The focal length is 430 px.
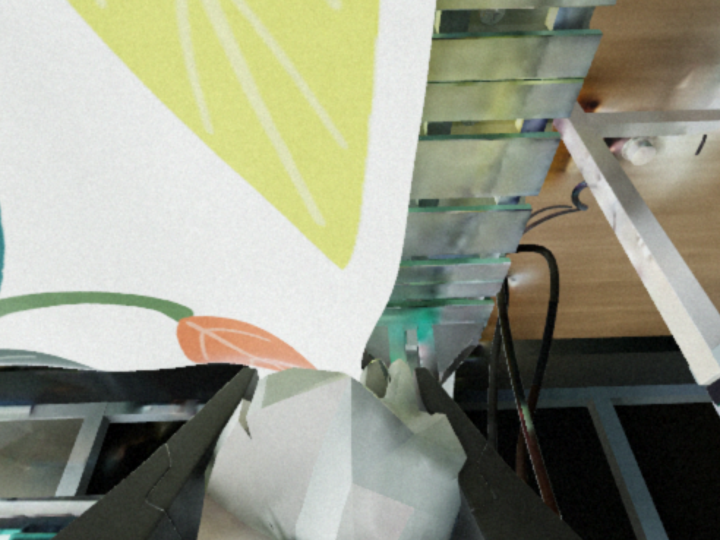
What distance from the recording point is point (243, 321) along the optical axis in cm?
25.5

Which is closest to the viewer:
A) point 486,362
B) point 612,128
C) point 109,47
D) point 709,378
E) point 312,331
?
point 109,47

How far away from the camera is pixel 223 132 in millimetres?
151

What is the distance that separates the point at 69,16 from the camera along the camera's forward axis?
0.419ft

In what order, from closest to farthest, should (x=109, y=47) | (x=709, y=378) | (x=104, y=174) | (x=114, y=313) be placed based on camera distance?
(x=109, y=47) → (x=104, y=174) → (x=114, y=313) → (x=709, y=378)

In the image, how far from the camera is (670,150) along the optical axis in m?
1.068

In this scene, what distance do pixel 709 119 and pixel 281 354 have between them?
0.946 m

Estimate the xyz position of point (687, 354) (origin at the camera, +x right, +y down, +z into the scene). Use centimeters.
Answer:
(40.0, 10.4, 52.3)

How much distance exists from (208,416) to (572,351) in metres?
1.890

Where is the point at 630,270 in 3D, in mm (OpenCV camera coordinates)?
(912, 0, 1444)

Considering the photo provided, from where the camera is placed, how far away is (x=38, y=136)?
0.163m

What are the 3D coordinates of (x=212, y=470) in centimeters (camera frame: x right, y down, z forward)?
(-3.1, 4.3, 9.2)

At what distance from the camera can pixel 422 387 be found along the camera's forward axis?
12.1 cm

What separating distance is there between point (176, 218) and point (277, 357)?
118mm

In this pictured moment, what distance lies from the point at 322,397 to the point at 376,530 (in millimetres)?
26

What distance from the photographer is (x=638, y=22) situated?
0.832 metres

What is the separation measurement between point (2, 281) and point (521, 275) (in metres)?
1.428

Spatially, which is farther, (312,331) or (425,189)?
(312,331)

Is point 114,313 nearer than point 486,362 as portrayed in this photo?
Yes

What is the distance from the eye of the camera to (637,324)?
172.1 centimetres

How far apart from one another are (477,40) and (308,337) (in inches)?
6.48

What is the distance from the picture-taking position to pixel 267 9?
0.367 feet

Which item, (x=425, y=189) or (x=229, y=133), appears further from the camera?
(x=425, y=189)
